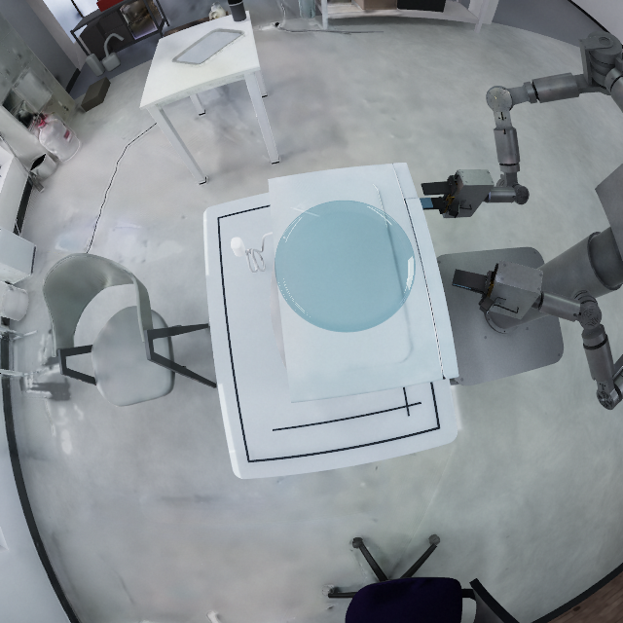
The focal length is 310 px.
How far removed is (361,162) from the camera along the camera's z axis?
1.77m

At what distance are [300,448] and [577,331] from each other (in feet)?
6.09

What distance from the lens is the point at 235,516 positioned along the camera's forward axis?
4.583 feet

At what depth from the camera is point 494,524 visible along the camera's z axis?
1259 millimetres

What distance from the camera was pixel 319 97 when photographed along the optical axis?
1930mm

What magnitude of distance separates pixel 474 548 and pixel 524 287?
1.72 meters

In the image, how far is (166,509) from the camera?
142.1 cm

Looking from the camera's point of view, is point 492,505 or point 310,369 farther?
point 492,505

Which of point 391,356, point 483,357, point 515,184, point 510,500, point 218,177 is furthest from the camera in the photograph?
point 218,177

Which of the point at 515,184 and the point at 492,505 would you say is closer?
the point at 515,184

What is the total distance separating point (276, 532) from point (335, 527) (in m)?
0.32

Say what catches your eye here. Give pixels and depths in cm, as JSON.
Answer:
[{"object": "tray", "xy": [199, 47], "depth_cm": 116.8}, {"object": "glass turntable", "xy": [356, 281], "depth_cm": 52.6}, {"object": "grey chair", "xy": [132, 374], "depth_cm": 115.2}, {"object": "swivel chair", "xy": [385, 604], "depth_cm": 85.0}]

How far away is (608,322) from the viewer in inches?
56.00

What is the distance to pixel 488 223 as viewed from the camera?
1627 millimetres

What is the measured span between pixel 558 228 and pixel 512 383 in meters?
1.13

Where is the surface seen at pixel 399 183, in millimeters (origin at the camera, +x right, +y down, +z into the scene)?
(179, -260, 576)

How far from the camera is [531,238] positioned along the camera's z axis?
1.59 m

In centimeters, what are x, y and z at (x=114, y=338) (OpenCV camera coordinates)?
(-88.5, 12.0, 119.4)
